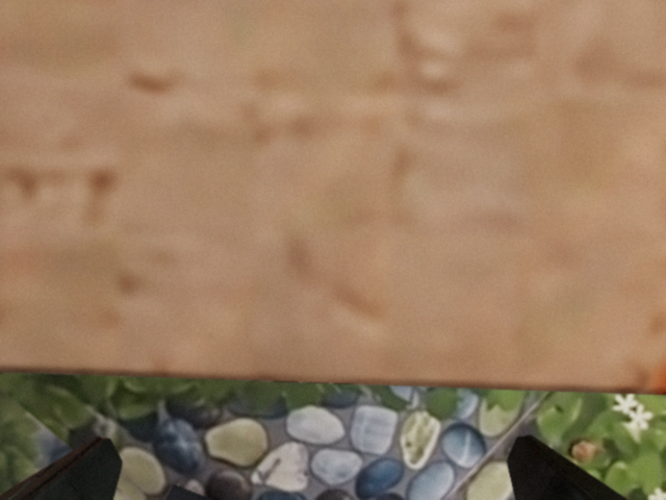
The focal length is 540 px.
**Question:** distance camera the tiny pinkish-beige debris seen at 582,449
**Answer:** 44.4 centimeters

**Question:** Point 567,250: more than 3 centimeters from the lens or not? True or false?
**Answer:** true

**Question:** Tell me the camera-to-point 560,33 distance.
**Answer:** 7.0 centimeters

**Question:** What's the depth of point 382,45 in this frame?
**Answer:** 7.0 centimeters

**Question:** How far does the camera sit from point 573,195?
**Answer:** 7.2 centimeters

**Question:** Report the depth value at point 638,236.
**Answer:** 7.2 centimeters

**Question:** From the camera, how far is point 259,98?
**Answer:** 7.1 centimeters

